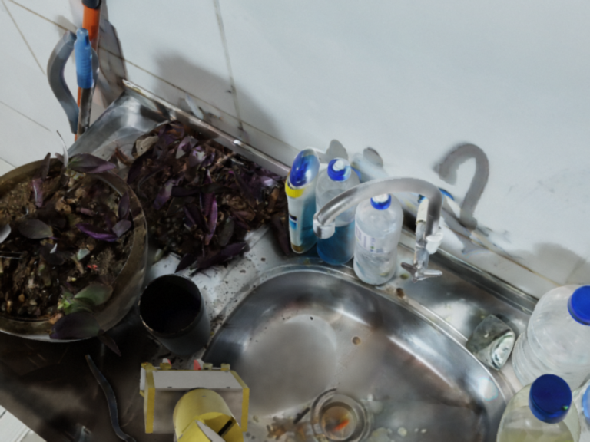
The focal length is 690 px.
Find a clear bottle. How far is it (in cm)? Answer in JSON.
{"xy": [377, 226], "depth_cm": 89.7}
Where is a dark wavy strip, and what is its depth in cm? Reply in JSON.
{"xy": [105, 383], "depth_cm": 100.8}
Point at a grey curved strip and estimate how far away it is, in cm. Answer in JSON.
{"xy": [61, 93], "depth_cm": 116.3}
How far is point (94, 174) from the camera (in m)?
1.009
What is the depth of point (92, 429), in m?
0.989
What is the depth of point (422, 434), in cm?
107.0
